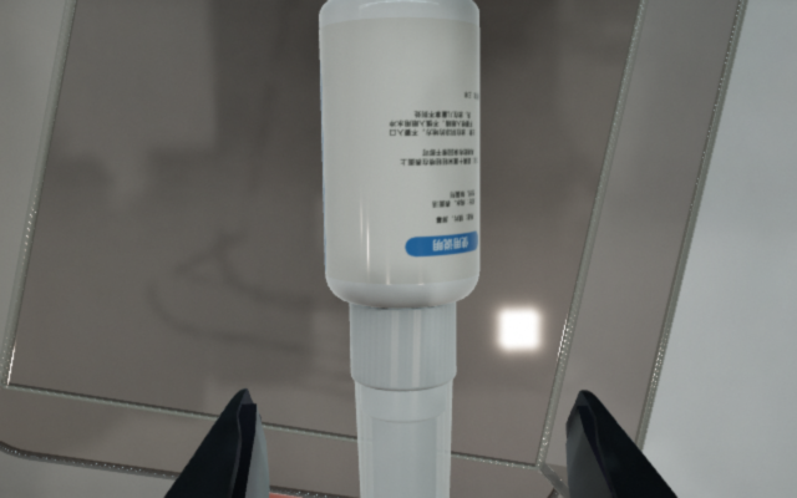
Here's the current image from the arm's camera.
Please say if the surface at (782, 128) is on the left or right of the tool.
right

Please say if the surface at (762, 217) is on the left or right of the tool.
right

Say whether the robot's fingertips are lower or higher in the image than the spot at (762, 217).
lower

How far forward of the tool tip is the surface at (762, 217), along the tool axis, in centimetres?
12.7

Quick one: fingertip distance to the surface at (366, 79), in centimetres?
6.0

